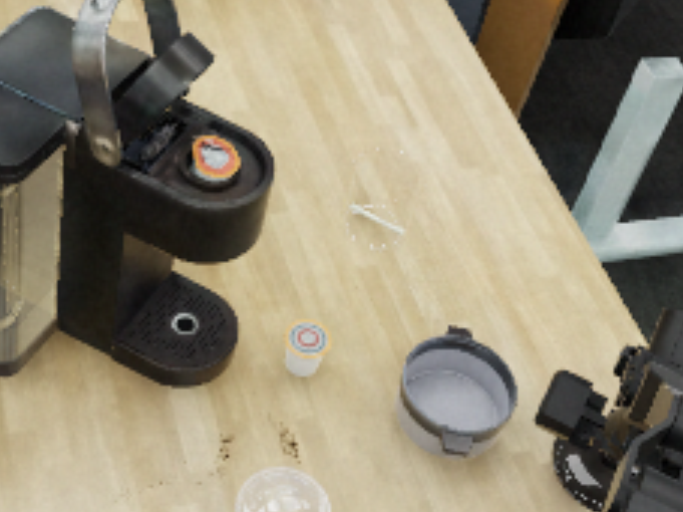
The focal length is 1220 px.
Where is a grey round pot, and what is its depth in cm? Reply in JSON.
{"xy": [452, 396], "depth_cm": 133.3}
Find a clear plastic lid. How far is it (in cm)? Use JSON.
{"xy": [269, 507], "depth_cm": 116.4}
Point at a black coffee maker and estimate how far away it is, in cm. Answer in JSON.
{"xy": [106, 236], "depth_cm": 116.1}
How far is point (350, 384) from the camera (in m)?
1.319
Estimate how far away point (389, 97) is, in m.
1.690
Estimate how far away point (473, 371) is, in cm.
134.4
